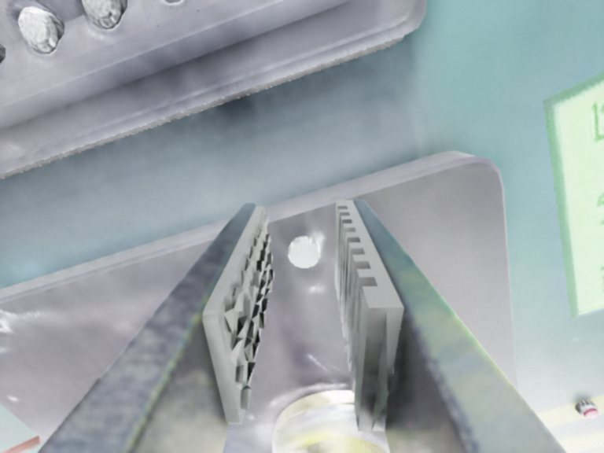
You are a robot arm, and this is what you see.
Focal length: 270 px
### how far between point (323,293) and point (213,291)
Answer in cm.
Approx. 6.1 cm.

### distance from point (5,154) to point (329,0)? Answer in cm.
Approx. 11.7 cm.

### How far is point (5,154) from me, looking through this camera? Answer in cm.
Approx. 9.1 cm.

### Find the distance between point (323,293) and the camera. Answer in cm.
Approx. 9.2 cm.

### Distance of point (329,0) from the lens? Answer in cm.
Approx. 7.1 cm.

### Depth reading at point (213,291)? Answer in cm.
Approx. 3.6 cm.

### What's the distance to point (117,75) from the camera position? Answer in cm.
Approx. 7.7 cm.

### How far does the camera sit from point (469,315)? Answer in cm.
Approx. 9.5 cm.

